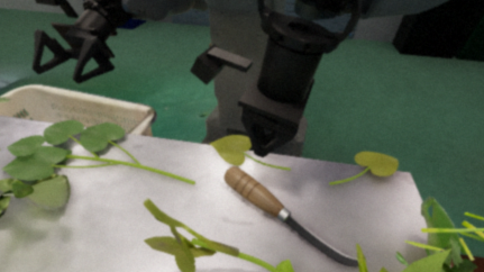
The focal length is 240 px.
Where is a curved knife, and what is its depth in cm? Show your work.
Pixel: (250, 189)
Opposite edges: (226, 170), (348, 266)
Span in the image = sqrt((348 - 226)^2 + (266 - 170)^2) = 155 px
Real span ≈ 17.1 cm
Depth = focal length * real span / span in the image = 240 * 17.1 / 155 = 26.5 cm
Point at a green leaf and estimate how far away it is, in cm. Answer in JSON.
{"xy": [230, 148], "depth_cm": 36.4}
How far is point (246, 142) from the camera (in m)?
0.367
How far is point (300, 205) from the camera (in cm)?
30.6
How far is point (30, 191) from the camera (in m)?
0.219
